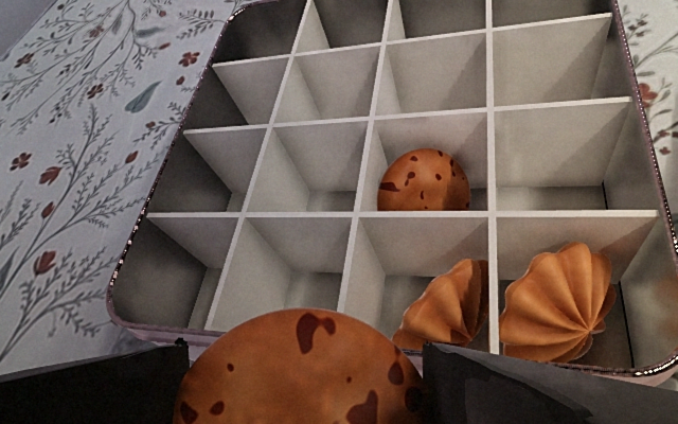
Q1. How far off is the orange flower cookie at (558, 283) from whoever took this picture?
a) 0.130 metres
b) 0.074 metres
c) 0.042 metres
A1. a) 0.130 metres

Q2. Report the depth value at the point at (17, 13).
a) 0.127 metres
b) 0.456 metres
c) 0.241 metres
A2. b) 0.456 metres

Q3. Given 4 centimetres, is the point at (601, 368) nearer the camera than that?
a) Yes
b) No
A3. b) No

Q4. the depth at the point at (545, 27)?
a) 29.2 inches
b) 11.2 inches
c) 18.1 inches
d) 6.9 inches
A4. d) 6.9 inches

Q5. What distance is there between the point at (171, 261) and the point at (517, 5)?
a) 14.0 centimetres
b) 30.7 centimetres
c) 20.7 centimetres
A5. c) 20.7 centimetres

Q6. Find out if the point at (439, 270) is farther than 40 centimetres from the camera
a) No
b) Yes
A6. a) No

